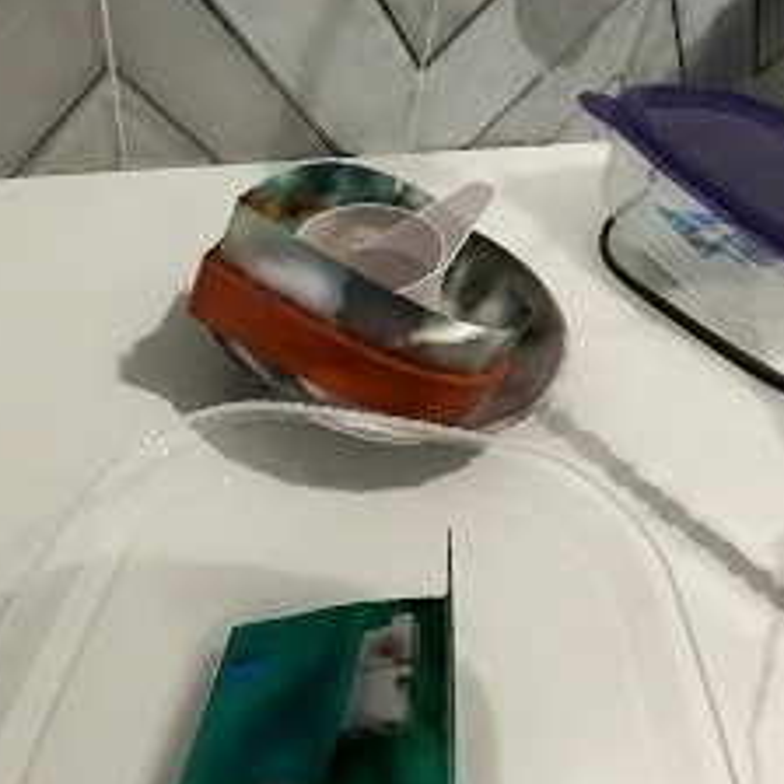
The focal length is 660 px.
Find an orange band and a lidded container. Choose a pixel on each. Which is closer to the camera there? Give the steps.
Orange band: pixel (369, 344), depth ≈ 19.7 cm
Lidded container: pixel (677, 243), depth ≈ 32.3 cm
Depths: 19.7 < 32.3
Answer: orange band
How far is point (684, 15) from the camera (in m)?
0.407
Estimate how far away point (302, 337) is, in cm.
19.3
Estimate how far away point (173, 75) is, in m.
0.277
